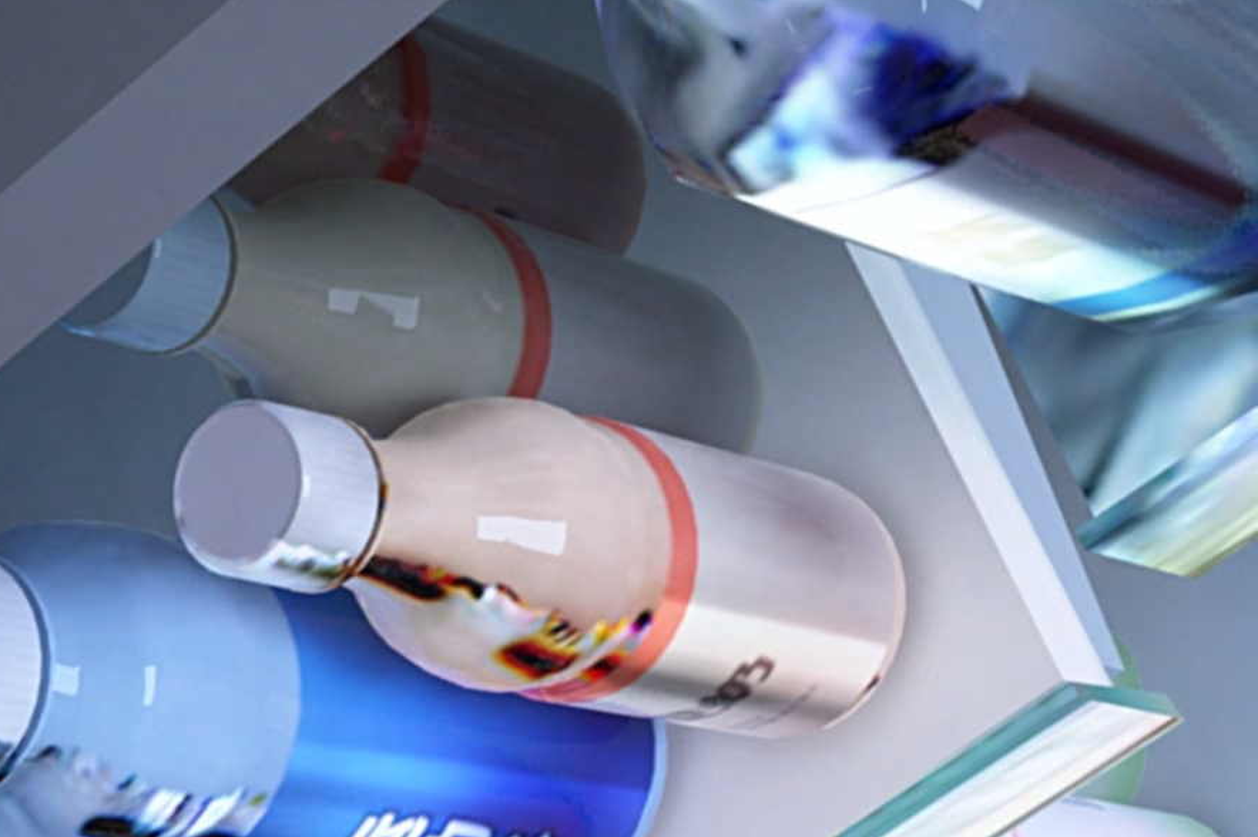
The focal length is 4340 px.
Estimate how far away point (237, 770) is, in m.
0.793
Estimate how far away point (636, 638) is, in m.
0.807
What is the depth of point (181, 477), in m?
0.750
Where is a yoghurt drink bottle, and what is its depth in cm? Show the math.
Position in the image: (794, 608)
Endpoints: (514, 691), (563, 410)
Apparent size = sqrt((563 - 514)^2 + (691 - 410)^2) = 285 px
True size ≈ 5.2 cm
Depth = focal length * true size / apparent size = 4340 * 5.2 / 285 = 79.2 cm
